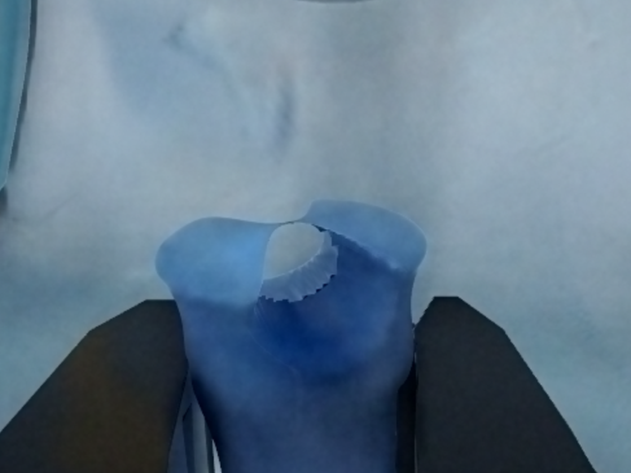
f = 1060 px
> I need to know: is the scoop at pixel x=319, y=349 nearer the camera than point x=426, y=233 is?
Yep.
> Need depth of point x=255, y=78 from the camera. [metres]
0.205
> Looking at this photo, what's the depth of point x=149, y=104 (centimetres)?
20.8
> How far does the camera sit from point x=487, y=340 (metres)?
0.102
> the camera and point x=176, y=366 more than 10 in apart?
Nope.
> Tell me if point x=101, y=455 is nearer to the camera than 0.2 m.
Yep.
